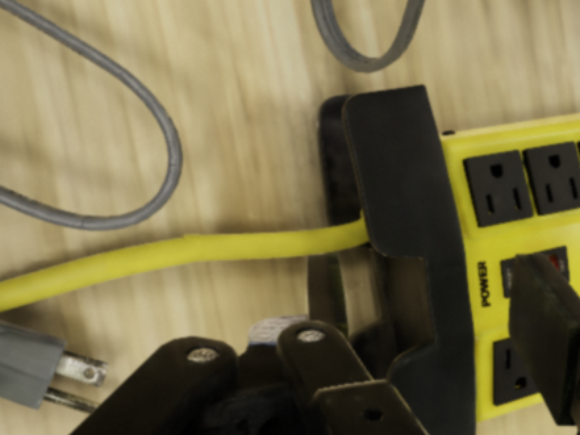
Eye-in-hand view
What's the range from the camera to the grey plug at (26,376)? (Unit: meters)
=> 0.244 m.
Looking at this photo, is the spot at pixel (505,87) farther from the camera than the yellow power strip cable at (234,250)? (Y/N)
=> Y.
Could you estimate how far the spot at pixel (375,298) is from the camera? (Unit: meters)
=> 0.313 m.
camera to the spot at pixel (88,404) distance pls
(Unit: meters)
=> 0.256 m.
Looking at this photo, what's the depth of the spot at pixel (307,183)? (Unit: meters)
=> 0.299 m.
The spot at pixel (389,53) and the spot at pixel (349,182): which is further from the camera?
=> The spot at pixel (349,182).
Distance of the spot at pixel (439,209) from the lens? (Unit: meters)
=> 0.267 m.
